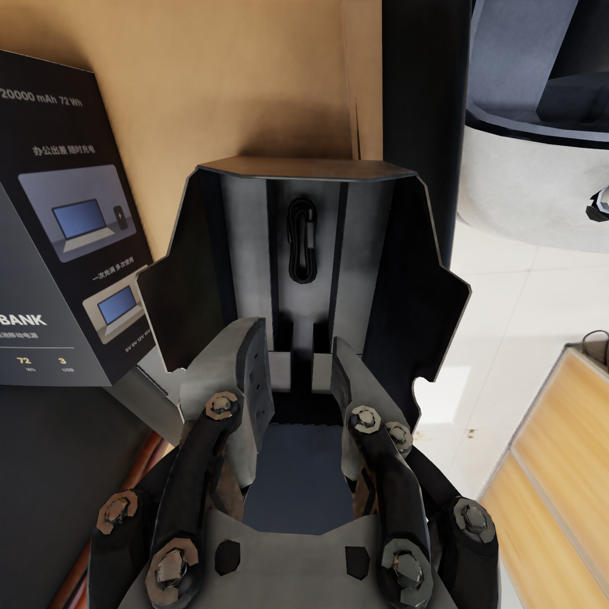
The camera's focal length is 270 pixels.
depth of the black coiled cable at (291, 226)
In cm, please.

~18.3 centimetres.

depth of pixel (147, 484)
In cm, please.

~7.6 centimetres.

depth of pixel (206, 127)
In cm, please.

~16.3 centimetres.

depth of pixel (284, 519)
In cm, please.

~19.0 centimetres.

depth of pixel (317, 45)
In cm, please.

~14.2 centimetres.

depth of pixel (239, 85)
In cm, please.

~15.2 centimetres.

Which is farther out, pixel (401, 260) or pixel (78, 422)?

Pixel (78, 422).

